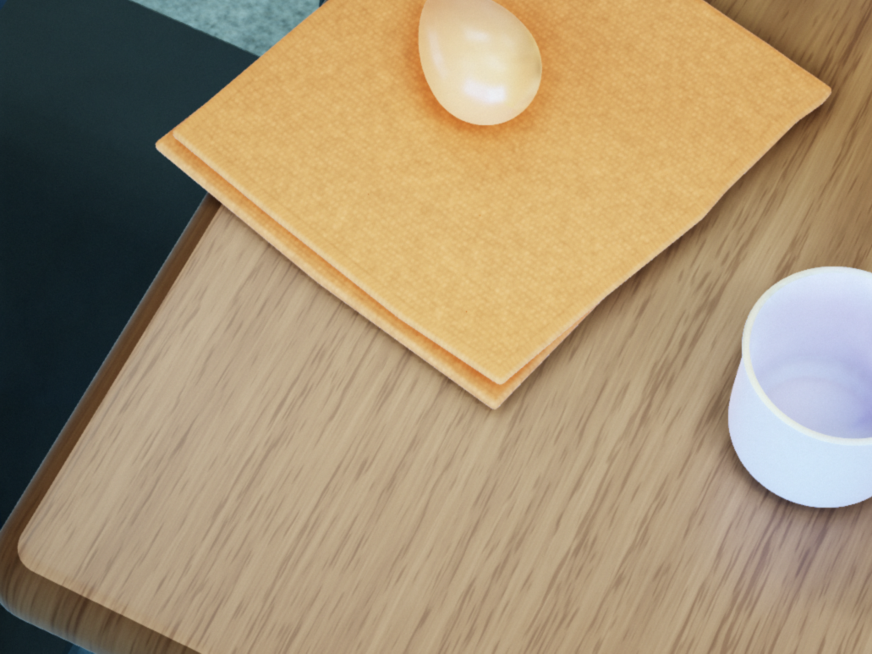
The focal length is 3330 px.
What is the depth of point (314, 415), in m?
0.879
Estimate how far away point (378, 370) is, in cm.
88.8
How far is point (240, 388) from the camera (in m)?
0.881
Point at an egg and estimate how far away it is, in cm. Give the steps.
Position in the image: (465, 60)
Endpoints: (420, 57), (540, 57)
Span in pixels = 540 - 420 = 120 px
Physical span: about 3.3 cm
Distance = focal length * physical span / span in pixels = 3330 * 3.3 / 120 = 91.6 cm
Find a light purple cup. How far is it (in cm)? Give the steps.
Position in the image: (823, 414)
Endpoints: (807, 269), (870, 496)
Span in pixels = sqrt((870 - 807)^2 + (496 - 269)^2) = 236 px
Physical span: about 6.2 cm
Distance = focal length * physical span / span in pixels = 3330 * 6.2 / 236 = 87.5 cm
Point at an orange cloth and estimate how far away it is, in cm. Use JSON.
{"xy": [623, 119], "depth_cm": 93.0}
